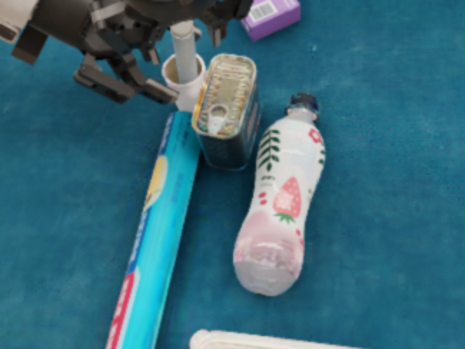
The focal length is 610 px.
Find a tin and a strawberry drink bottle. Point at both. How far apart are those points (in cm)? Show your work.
Tin: at (243, 138), depth ≈ 65.2 cm
Strawberry drink bottle: at (299, 143), depth ≈ 62.6 cm
Gap across the image ≈ 5.6 cm
Depth gap = 65.2 - 62.6 = 2.6 cm
Total distance = sqrt(gap across the image^2 + depth gap^2) = sqrt(5.6^2 + 2.6^2) = 6.2 cm
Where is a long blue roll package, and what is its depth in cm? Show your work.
Location: (148, 278)
Opposite edges: (134, 243), (177, 254)
Span in pixels = sqrt((177 - 134)^2 + (254 - 243)^2) = 44 px
Physical span ≈ 4.5 cm
Distance = focal length * physical span / span in pixels = 610 * 4.5 / 44 = 62.4 cm
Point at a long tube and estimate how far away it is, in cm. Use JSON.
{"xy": [186, 73], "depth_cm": 63.0}
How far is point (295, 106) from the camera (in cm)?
66.6
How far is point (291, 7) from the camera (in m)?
0.756
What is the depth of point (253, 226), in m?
0.598
